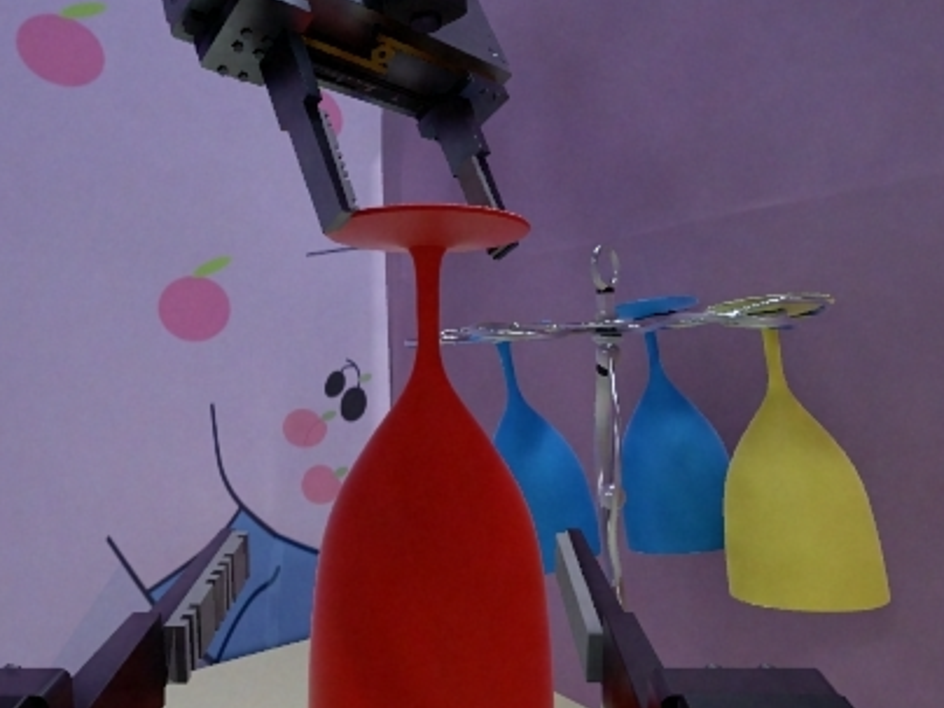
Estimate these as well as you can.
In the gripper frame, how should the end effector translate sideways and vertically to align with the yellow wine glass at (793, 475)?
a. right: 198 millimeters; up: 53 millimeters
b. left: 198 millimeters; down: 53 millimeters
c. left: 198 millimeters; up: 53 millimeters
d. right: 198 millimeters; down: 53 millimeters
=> d
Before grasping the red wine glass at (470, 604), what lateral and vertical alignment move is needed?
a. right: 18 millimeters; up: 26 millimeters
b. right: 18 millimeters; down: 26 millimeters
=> b
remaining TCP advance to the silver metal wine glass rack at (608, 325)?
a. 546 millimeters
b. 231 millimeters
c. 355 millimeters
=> b
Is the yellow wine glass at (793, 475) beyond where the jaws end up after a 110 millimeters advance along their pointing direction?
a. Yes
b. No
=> a
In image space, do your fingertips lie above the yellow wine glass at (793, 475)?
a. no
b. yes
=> a
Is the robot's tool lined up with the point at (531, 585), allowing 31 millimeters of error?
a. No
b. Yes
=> a
